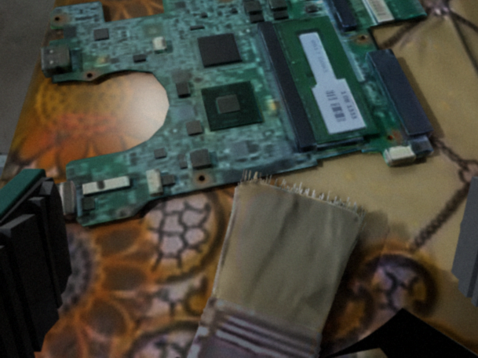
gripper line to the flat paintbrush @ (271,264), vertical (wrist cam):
4 centimetres down
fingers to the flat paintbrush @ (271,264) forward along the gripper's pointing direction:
5 centimetres
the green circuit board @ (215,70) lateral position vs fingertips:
2 centimetres left
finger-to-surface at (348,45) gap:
15 centimetres
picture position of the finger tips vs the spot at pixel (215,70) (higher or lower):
lower
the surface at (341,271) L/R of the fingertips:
right
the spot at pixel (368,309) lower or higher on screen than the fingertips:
lower
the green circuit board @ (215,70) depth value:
21 centimetres
